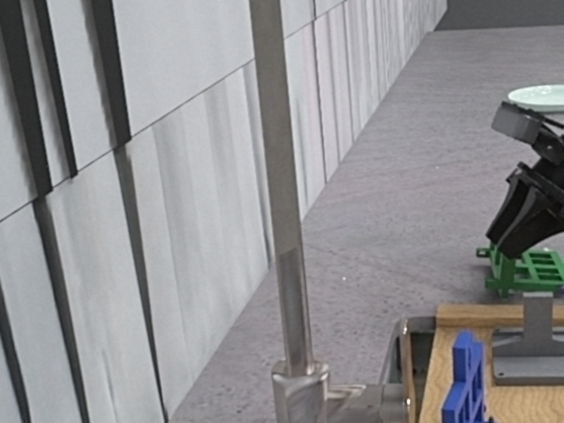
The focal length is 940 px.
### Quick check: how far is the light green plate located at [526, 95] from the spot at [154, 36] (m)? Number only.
1.346

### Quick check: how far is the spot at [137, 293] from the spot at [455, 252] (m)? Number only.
0.528

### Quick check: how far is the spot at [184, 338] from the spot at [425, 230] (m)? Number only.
0.491

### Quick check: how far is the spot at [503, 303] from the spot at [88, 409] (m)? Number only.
0.514

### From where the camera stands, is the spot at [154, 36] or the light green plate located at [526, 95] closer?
spot at [154, 36]

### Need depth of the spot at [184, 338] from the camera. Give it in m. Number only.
0.915

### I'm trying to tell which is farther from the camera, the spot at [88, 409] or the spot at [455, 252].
spot at [455, 252]

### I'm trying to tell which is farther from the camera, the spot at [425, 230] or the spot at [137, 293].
spot at [425, 230]

